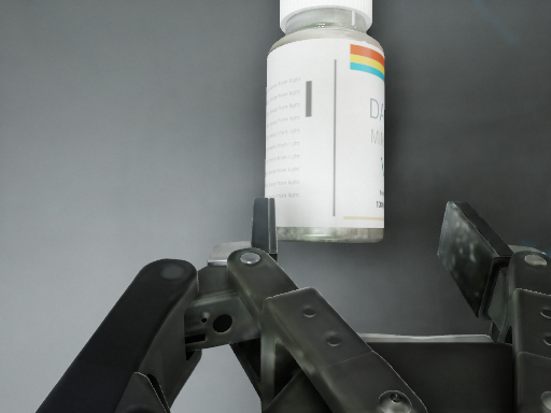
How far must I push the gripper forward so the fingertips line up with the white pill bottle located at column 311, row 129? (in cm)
2.8 centimetres
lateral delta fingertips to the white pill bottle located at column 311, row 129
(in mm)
14 millimetres to the left
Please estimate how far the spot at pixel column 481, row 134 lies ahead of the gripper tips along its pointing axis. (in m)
0.074 metres
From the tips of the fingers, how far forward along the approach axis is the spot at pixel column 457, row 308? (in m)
0.035 metres
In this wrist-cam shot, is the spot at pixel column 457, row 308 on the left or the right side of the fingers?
right
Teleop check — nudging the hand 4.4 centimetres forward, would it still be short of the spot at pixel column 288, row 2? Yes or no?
yes
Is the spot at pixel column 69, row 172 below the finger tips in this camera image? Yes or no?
no
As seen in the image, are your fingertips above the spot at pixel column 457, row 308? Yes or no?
yes
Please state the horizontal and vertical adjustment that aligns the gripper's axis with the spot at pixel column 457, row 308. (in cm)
5.9 centimetres to the right, then 6.6 centimetres down
